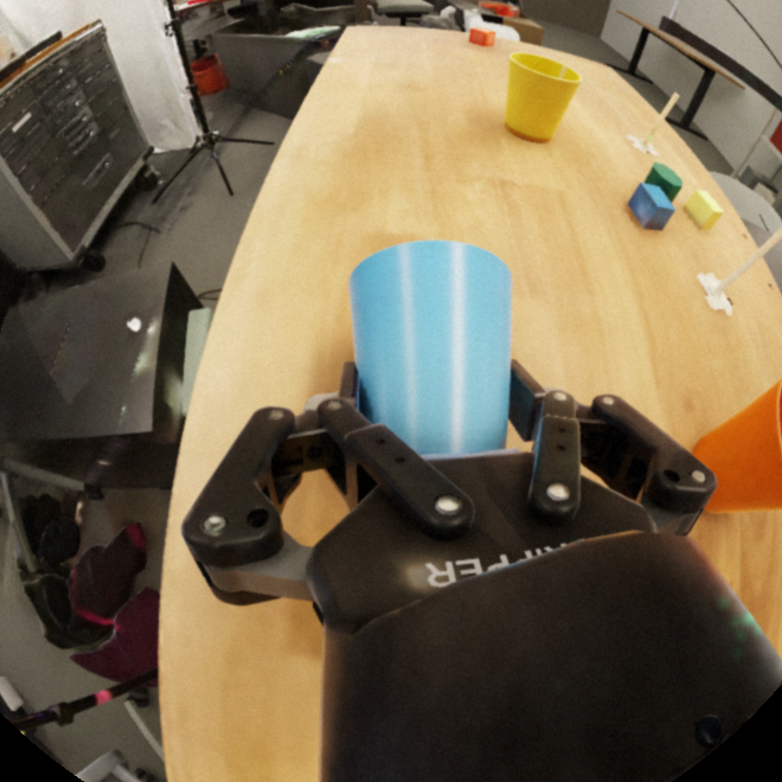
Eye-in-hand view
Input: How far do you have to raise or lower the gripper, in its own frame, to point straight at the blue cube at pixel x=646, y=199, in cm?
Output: The up/down offset of the blue cube at pixel x=646, y=199 from the tool axis, in gripper coordinates, is 10.8 cm up.
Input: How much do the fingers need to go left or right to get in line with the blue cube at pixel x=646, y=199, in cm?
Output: That's 23.0 cm to the right.
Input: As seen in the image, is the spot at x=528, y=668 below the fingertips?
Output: Yes.
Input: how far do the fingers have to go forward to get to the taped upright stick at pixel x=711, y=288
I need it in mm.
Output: Close to 76 mm.
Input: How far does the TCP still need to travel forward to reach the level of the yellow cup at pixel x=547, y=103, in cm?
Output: About 18.2 cm, forward only.
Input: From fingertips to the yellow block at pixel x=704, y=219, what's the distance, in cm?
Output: It measures 37.7 cm.
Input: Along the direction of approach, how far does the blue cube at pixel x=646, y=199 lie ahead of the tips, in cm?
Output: 12.7 cm more.
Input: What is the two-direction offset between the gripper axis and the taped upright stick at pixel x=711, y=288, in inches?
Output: To center the taped upright stick at pixel x=711, y=288 on the tool axis, the gripper moves 11.4 in to the right and 1.5 in up.
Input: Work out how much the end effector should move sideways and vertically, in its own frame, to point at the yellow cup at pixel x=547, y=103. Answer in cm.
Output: To center the yellow cup at pixel x=547, y=103 on the tool axis, the gripper moves 14.8 cm to the right and 19.6 cm up.
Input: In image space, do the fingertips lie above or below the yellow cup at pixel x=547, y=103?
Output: In the 2D image, the fingertips are below the yellow cup at pixel x=547, y=103.
